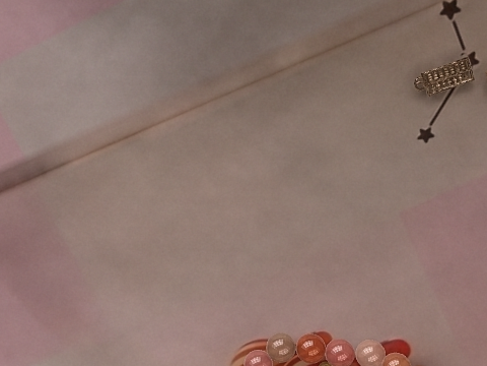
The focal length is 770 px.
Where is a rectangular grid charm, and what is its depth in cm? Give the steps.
Location: (426, 86)
Edges: (415, 88), (471, 68)
Size in the image = √((471 - 415)² + (88 - 68)²) = 59 px
Actual size ≈ 1.9 cm
Distance = focal length × actual size / size in the image = 770 × 1.9 / 59 = 24.8 cm
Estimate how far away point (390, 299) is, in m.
0.274
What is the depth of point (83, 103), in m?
0.260
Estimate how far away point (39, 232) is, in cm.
27.3
